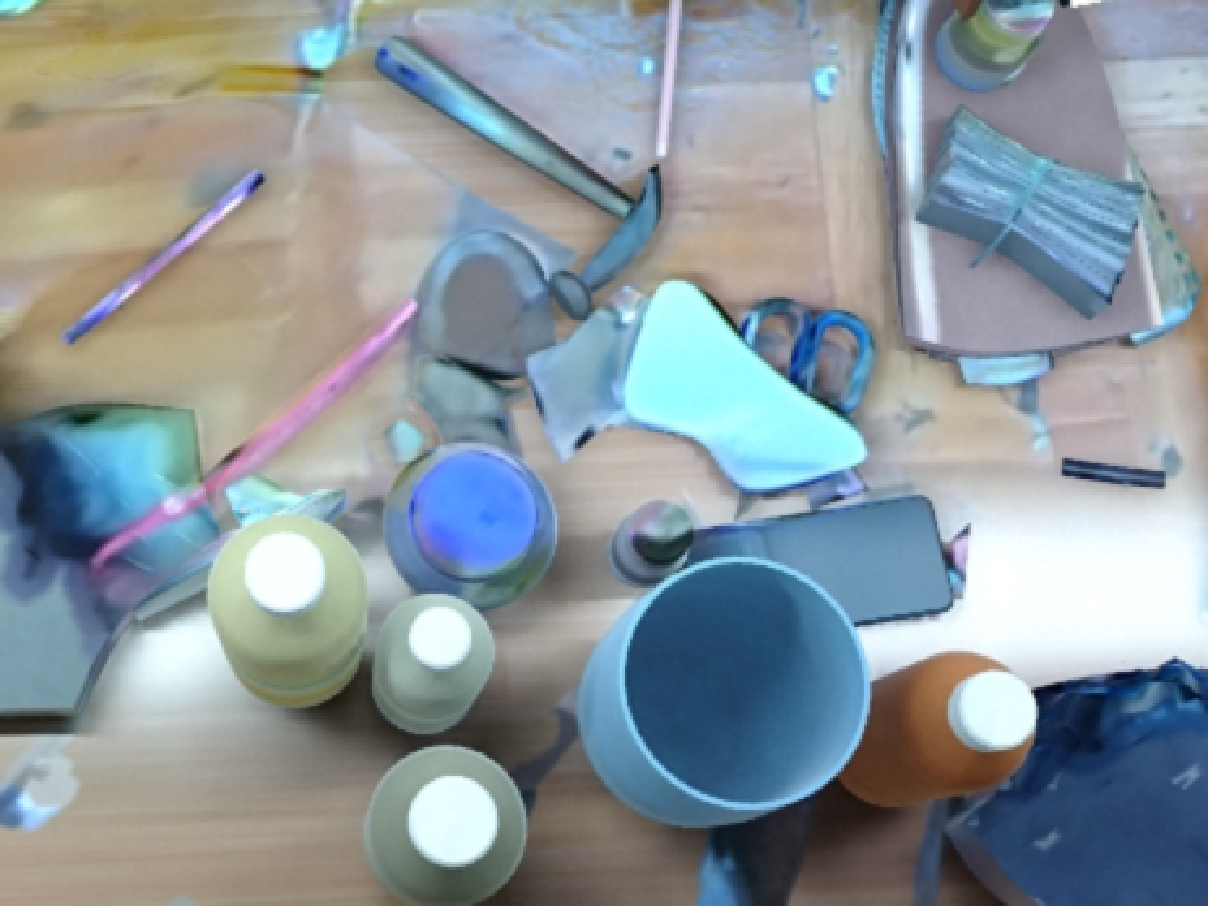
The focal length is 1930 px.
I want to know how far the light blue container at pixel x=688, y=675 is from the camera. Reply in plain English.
About 119cm from the camera.
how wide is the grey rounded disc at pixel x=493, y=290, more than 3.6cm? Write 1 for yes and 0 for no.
1
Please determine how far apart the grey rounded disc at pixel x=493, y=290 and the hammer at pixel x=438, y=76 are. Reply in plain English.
approx 14cm
